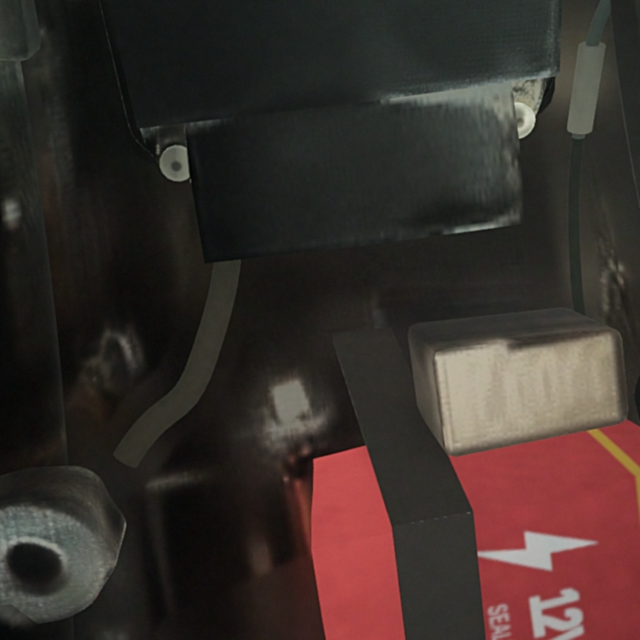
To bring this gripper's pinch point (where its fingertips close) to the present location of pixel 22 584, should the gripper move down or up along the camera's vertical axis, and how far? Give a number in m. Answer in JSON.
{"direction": "down", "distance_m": 0.054}

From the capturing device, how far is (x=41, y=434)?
18.1 cm

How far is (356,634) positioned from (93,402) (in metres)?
0.111

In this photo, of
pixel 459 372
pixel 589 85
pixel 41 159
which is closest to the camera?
pixel 459 372

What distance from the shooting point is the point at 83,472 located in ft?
0.557

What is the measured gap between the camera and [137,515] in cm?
23.5

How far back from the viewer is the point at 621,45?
0.646ft

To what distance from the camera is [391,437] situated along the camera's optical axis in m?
0.204

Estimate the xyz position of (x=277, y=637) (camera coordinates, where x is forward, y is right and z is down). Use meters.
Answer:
(0.226, -0.013, 0.096)

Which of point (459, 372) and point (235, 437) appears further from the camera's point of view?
point (235, 437)

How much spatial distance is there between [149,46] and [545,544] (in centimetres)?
16.1

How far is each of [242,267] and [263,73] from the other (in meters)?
0.076

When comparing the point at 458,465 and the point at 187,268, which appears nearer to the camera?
the point at 458,465

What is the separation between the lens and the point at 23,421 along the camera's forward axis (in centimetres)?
17.8

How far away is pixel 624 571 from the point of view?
0.624ft

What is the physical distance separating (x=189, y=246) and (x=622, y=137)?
14.6cm

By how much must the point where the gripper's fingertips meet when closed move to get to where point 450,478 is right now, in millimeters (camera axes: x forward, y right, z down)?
(77, 34, 34)

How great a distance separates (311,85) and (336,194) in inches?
1.15

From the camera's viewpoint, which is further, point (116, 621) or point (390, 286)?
point (390, 286)

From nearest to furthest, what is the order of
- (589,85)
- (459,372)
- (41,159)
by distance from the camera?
(459,372) < (589,85) < (41,159)

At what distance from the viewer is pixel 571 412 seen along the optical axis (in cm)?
18.8

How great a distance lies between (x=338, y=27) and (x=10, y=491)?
137 millimetres

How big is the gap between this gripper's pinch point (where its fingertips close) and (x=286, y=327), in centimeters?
13.9

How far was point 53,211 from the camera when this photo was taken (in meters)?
0.242

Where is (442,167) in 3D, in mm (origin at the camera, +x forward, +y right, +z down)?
(202, 33, -41)

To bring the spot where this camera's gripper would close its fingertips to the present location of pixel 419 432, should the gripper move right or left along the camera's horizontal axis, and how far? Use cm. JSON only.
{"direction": "right", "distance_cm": 2.8}

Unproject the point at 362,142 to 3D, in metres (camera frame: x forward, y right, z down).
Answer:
(0.200, 0.012, -0.048)
